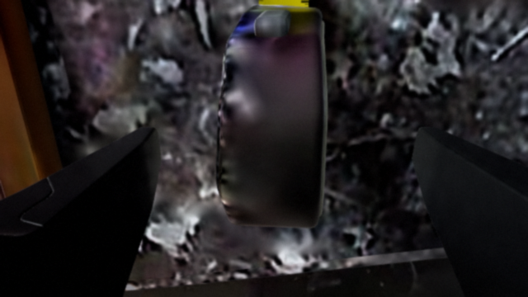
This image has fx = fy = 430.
Guess how far the tape measure at x=256, y=110 is from the lens.
Answer:
0.117 m
The tape measure at x=256, y=110: lateral and vertical shift needed to align the TCP?
Answer:
0.008 m left and 0.007 m up
Along the gripper's forward direction, how far do the fingertips have left to the spot at x=288, y=31?
Answer:
0.032 m
Advance the TCP 0.02 m along its approach direction: would it remain short of the spot at x=304, y=22? Write 1 for yes and 0 for no.
Answer:
1
I need to line up with the spot at x=304, y=22. How far sideways?
Answer:
0.007 m right
Where is the spot at x=297, y=111 left-right relative to the gripper fingers, and how far?
Answer:
0.003 m right
The spot at x=288, y=31 — how much sideways and how much up or down to line up?
Answer:
0.001 m right and 0.022 m up
